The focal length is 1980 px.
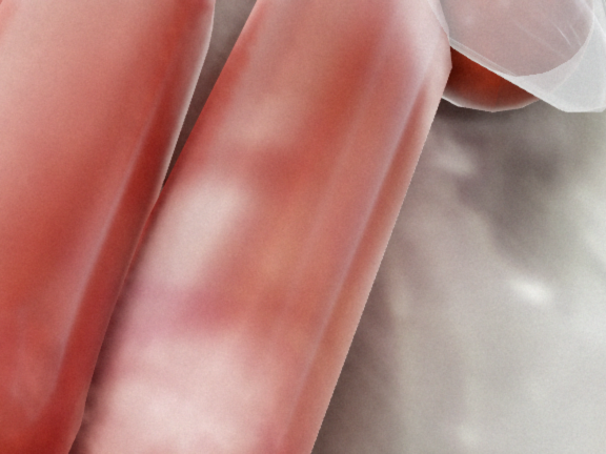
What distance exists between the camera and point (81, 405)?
1.051 feet

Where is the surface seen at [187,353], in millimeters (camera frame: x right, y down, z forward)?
(-19, 21, 324)

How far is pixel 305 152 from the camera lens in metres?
0.362

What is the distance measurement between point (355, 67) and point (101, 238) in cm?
7.0

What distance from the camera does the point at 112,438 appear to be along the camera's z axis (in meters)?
0.319

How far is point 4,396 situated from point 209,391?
0.036 metres

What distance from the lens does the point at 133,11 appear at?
0.389 m

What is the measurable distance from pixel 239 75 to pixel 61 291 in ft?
0.262

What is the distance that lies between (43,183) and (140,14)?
65 mm

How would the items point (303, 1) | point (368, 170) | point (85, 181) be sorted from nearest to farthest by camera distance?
point (85, 181) < point (368, 170) < point (303, 1)

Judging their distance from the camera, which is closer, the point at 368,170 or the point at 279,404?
the point at 279,404

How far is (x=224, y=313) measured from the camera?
13.06 inches

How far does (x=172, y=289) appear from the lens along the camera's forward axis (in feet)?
1.103

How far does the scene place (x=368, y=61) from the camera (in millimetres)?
384

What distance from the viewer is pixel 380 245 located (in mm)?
371

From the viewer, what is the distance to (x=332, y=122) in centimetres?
36.9

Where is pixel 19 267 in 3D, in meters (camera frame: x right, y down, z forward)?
(-0.045, 0.006, 0.316)

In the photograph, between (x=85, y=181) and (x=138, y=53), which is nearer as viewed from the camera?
(x=85, y=181)

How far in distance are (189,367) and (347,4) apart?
10.1 cm

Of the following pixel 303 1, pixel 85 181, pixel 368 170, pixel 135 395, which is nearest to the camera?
pixel 135 395

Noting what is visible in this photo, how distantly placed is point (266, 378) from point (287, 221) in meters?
0.034

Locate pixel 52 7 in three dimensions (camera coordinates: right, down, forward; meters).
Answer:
(-0.048, -0.042, 0.382)
